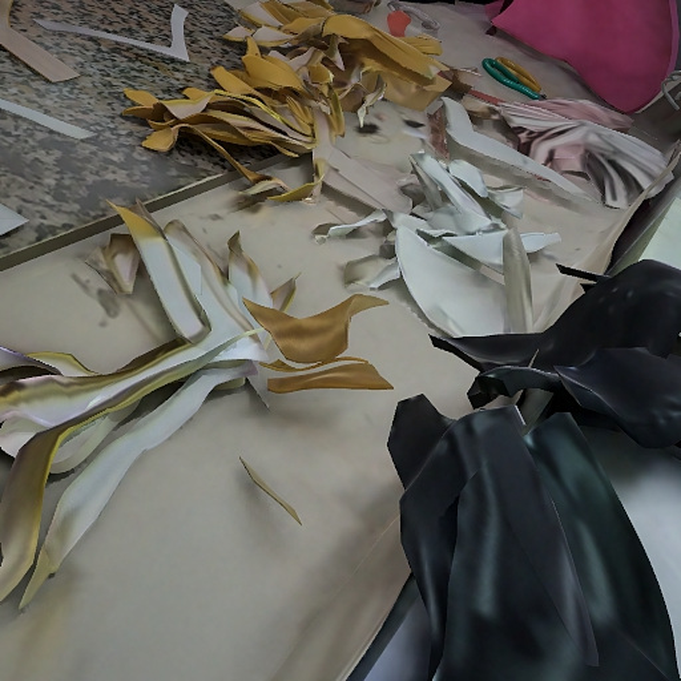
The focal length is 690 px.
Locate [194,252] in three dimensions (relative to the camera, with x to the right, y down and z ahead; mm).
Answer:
(-106, -64, 499)

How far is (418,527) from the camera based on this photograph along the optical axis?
28.4 centimetres

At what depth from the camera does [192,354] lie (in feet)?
1.358

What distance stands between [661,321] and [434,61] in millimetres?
576

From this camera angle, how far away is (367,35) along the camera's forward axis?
2.671 feet

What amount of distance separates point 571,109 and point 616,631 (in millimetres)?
913

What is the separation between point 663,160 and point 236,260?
0.710 meters

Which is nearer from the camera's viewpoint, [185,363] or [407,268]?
[185,363]

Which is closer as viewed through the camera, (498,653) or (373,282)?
(498,653)

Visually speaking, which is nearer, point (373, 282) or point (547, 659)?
point (547, 659)

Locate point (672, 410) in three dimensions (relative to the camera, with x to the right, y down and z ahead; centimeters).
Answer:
(17.0, 3.6, 35.3)

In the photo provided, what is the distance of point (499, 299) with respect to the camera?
0.600 metres

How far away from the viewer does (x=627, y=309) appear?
42.5 centimetres

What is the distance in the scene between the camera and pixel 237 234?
53.7 cm

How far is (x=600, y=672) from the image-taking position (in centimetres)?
23.7

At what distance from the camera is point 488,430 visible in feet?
1.009

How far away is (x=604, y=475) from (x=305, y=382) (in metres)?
0.191

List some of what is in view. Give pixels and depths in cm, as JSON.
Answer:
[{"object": "curled strips", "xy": [65, 394], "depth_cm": 37.3}]
